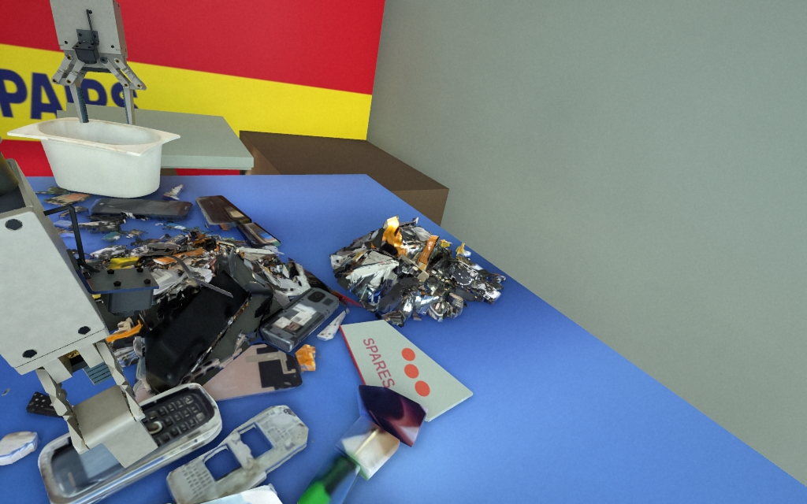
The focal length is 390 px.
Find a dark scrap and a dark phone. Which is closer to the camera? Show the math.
Dark scrap: pixel (267, 307), depth ≈ 49.1 cm
Dark phone: pixel (192, 338), depth ≈ 40.8 cm
Compare the depths: 40.8 < 49.1
Answer: dark phone
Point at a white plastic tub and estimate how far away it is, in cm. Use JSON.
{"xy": [118, 155], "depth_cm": 67.4}
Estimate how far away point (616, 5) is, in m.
0.85
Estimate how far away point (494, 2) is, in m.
1.12
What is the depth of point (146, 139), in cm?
77.6
